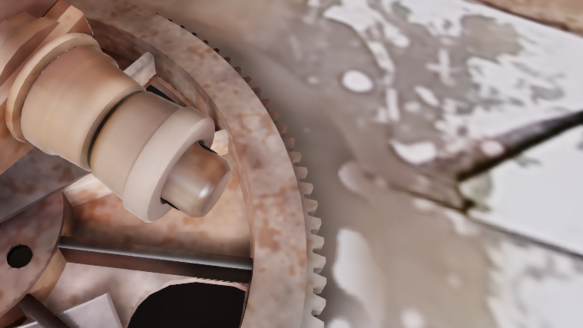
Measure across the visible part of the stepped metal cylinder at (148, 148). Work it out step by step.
Real size ~ 3.0 cm
Endpoints: (118, 197), (177, 104)
Size in pixels = sqrt((177 - 118)**2 + (197 - 104)**2) = 110 px
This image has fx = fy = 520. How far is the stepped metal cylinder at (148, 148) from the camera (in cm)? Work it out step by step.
Depth = focal length * real size / size in pixels = 520 * 3.0 / 110 = 14.2 cm
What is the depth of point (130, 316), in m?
0.217
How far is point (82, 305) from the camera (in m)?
0.205
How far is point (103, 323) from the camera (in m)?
0.200
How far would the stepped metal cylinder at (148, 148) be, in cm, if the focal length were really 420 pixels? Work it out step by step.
Depth = focal length * real size / size in pixels = 420 * 3.0 / 110 = 11.5 cm
